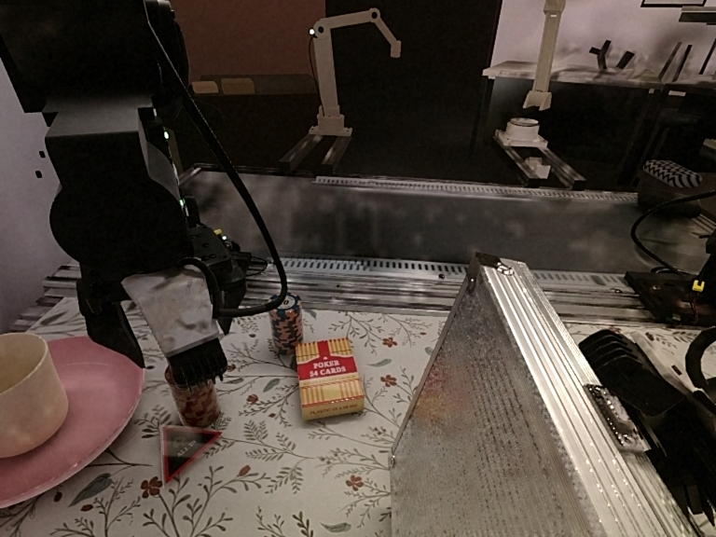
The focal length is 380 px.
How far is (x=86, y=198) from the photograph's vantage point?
6.91 inches

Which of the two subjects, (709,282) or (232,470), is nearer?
(232,470)

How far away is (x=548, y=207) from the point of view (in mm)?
873

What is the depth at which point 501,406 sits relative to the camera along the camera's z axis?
160 mm

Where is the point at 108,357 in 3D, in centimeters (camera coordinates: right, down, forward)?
(-29.3, 10.5, 45.2)

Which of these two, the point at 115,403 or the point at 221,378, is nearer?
the point at 221,378

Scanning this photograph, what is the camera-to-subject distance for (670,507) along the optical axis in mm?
109

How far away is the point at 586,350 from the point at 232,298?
265mm

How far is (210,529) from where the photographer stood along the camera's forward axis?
31.4 cm

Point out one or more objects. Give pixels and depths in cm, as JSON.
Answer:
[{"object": "zigzag pouch", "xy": [691, 180], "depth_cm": 96.7}]

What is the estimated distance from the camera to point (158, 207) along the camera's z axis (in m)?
0.191

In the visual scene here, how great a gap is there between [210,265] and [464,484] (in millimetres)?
230

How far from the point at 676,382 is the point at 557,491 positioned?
0.140 metres

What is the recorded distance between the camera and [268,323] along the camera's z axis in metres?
0.526

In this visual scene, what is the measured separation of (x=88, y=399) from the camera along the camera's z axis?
0.412 metres

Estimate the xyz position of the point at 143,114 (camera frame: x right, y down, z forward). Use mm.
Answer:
(-117, -84, 209)

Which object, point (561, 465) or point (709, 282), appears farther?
point (709, 282)

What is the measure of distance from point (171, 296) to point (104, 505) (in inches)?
8.37
